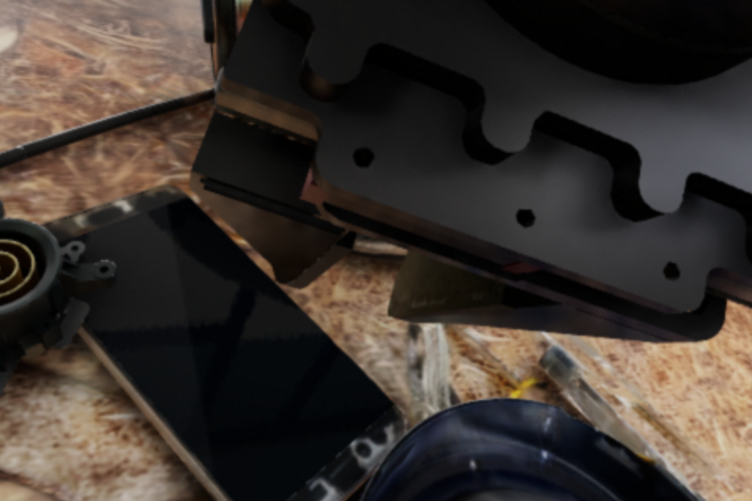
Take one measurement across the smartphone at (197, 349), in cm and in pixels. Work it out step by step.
Actual span ≈ 14.7 cm
Endpoints: (64, 216), (346, 497)
Span in the image = √((346 - 64)² + (497 - 216)²) = 398 px
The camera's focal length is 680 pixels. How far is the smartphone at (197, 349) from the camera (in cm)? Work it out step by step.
Distance from the camera = focal length × actual span / span in the image = 680 × 14.7 / 398 = 25.1 cm
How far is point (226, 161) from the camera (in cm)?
8.6
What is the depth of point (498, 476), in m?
0.25
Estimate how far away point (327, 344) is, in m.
0.26
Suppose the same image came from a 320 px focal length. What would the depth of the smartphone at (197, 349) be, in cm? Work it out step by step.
Distance from the camera = focal length × actual span / span in the image = 320 × 14.7 / 398 = 11.8 cm
